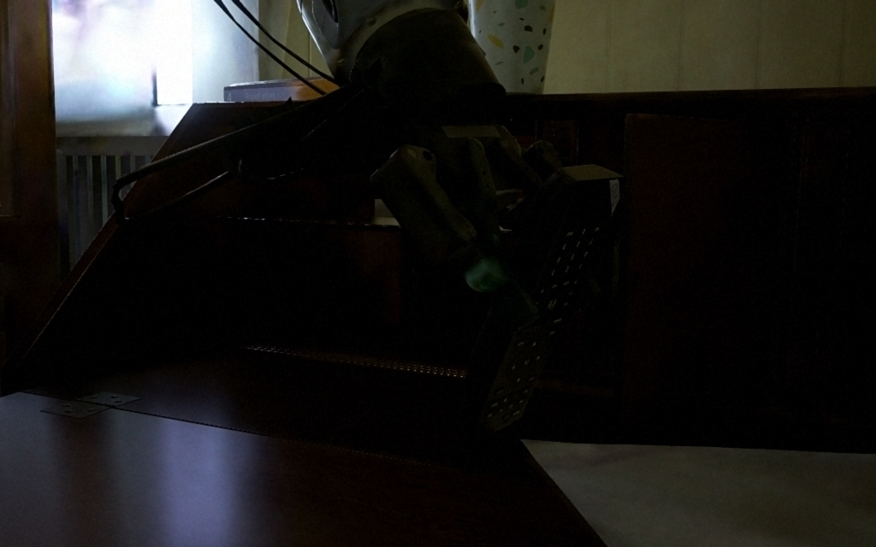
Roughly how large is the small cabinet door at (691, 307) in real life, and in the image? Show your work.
Actual span ≈ 22.2 cm
Edge pixels: (684, 415), (704, 117)
Span in pixels = √((704 - 684)² + (415 - 117)²) = 299 px
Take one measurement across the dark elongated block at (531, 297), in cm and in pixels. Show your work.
Actual span ≈ 16.5 cm
Edge pixels: (465, 444), (592, 164)
Span in pixels = √((592 - 465)² + (444 - 164)²) = 307 px
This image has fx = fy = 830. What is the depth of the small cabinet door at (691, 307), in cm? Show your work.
Depth = focal length · actual span / span in pixels = 830 · 22.2 / 299 = 61.6 cm
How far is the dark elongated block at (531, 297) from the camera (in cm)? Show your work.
Depth = focal length · actual span / span in pixels = 830 · 16.5 / 307 = 44.6 cm
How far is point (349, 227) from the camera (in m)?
0.81
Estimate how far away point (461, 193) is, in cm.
43.6
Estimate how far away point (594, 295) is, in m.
0.45
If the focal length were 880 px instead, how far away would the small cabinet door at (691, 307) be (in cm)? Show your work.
Depth = focal length · actual span / span in pixels = 880 · 22.2 / 299 = 65.3 cm
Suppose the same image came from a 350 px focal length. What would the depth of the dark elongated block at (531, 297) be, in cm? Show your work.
Depth = focal length · actual span / span in pixels = 350 · 16.5 / 307 = 18.8 cm
